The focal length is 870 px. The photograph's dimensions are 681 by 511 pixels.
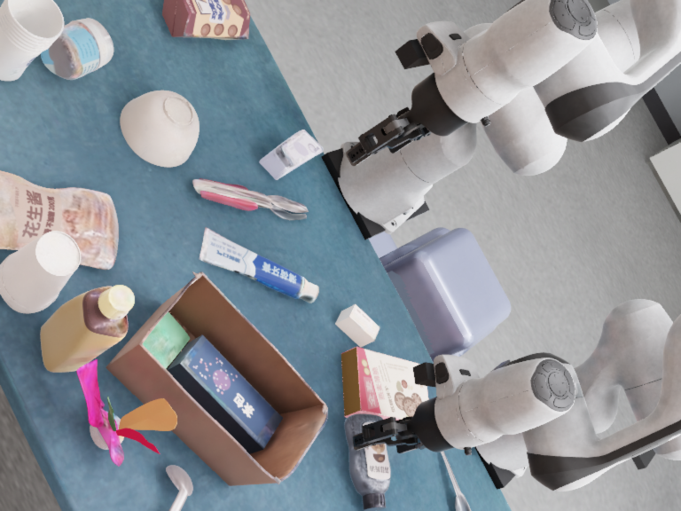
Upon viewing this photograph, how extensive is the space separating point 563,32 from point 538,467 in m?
0.575

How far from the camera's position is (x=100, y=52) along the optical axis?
1234mm

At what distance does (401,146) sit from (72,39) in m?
0.474

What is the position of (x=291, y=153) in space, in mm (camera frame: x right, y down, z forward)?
(-81, -169, 1437)

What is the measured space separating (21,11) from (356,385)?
28.40 inches

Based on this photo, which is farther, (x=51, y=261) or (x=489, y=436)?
(x=489, y=436)

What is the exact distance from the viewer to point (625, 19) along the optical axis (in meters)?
1.342

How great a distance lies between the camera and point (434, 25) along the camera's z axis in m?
1.045

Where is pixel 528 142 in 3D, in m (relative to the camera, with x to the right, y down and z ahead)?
(0.290, -0.174, 1.343)

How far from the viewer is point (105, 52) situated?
48.96 inches

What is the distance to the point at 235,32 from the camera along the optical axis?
1.493 m

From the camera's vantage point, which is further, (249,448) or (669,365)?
(249,448)

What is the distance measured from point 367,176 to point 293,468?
0.600 metres

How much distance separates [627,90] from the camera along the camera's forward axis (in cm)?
103.3

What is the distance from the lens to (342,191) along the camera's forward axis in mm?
1558

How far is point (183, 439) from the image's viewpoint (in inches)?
45.22

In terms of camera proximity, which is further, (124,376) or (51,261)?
(124,376)
